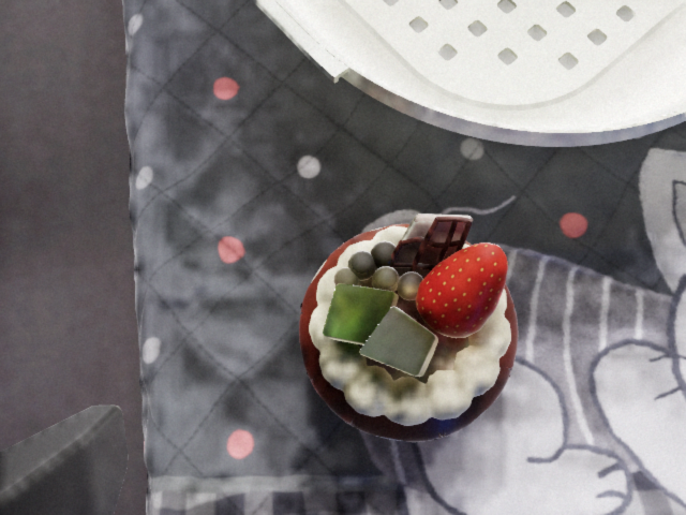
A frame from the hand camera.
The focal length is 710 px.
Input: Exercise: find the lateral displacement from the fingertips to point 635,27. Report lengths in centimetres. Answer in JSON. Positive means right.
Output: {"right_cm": 10.2}
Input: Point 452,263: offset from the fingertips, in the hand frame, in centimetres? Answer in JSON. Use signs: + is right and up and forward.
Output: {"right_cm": 1.9, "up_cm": 0.0, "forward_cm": 8.5}
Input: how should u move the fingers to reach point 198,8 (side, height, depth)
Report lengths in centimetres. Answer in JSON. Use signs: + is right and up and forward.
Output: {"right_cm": -7.0, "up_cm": 7.0, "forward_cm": 21.3}
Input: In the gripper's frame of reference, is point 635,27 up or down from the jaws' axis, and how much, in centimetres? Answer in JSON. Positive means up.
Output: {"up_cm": 6.2}
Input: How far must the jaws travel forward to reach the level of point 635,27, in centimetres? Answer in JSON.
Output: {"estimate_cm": 19.5}
